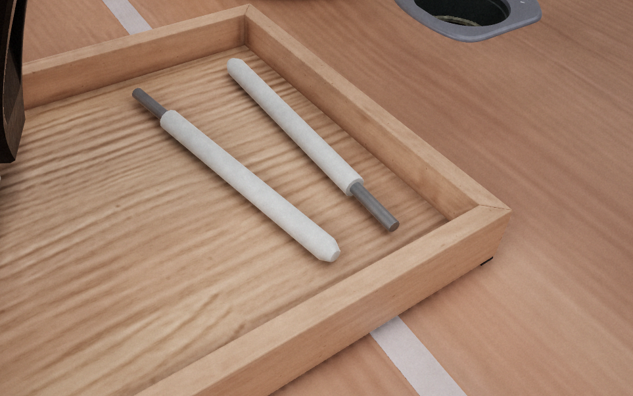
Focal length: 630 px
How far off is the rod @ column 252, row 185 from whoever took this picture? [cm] approximately 21.2 cm
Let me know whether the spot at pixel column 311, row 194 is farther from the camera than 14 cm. yep
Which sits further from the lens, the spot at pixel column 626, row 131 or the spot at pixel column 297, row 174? the spot at pixel column 626, row 131
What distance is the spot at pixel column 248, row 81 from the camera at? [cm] approximately 25.6 cm
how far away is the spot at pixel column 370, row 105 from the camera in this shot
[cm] approximately 23.6 cm
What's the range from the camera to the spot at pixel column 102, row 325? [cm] approximately 17.7 cm
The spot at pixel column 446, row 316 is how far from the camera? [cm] approximately 20.1 cm
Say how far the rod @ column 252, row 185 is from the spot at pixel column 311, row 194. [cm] approximately 2.3 cm
